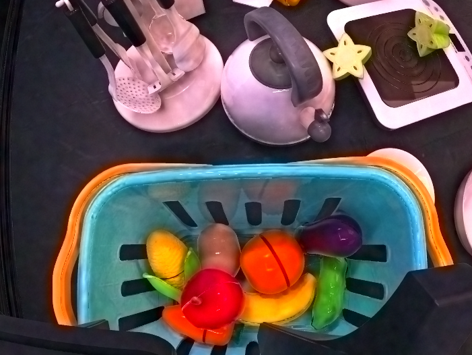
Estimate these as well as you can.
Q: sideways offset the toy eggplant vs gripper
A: right 12.5cm
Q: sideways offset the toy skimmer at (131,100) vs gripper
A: left 5.6cm
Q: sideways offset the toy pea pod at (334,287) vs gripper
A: right 13.2cm
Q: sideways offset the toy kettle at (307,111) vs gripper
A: right 11.0cm
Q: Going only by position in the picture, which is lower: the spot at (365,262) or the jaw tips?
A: the jaw tips
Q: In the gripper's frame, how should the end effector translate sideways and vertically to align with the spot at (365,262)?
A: right 15.2cm, down 3.7cm
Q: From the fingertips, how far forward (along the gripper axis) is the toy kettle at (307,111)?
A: 17.1cm
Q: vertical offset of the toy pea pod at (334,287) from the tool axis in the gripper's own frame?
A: down 6.8cm
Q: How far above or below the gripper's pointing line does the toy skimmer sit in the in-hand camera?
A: up 6.9cm
